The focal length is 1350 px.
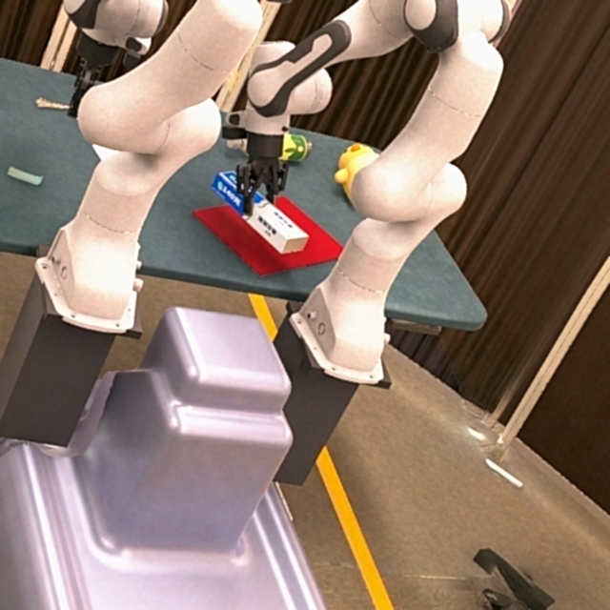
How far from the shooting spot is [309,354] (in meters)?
2.506

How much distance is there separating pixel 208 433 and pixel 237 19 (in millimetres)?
707

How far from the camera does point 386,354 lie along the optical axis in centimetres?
398.2

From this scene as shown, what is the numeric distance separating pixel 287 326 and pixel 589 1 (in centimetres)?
134.0

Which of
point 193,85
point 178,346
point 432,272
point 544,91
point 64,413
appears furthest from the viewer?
point 544,91

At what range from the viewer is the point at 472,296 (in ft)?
9.850

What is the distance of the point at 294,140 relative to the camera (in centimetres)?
312.8

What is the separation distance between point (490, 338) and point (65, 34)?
142.7cm

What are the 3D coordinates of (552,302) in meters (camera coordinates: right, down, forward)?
(0.676, -0.007, 3.702)

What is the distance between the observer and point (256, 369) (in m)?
2.366

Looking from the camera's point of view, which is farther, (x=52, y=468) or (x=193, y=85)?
(x=52, y=468)

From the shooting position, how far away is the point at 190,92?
2.129 m

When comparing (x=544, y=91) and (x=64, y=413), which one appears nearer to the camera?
(x=64, y=413)

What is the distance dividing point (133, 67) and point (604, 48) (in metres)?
1.425

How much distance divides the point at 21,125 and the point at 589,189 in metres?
1.545

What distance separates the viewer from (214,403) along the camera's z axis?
2.334 meters

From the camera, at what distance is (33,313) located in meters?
2.419

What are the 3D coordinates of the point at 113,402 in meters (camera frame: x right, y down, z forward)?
(-0.354, 0.181, 2.506)

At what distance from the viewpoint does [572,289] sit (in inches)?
144.23

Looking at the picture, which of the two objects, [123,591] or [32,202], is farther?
[32,202]

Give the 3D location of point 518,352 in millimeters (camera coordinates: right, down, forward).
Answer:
(599, 132, 3789)

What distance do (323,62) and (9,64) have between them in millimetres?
859

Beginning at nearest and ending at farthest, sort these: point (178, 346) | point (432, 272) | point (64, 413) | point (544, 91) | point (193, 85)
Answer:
1. point (193, 85)
2. point (178, 346)
3. point (64, 413)
4. point (432, 272)
5. point (544, 91)
